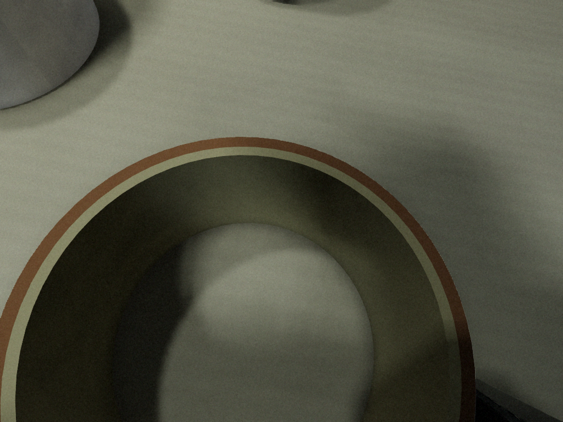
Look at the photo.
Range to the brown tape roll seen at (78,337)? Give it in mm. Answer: Roughly 79 millimetres
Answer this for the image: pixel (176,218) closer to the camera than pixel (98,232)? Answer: No
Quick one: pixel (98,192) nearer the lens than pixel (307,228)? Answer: Yes
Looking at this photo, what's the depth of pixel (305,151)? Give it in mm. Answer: Roughly 79 millimetres
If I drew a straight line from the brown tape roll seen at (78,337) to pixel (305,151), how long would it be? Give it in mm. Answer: Roughly 67 millimetres
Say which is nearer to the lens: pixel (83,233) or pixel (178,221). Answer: Pixel (83,233)
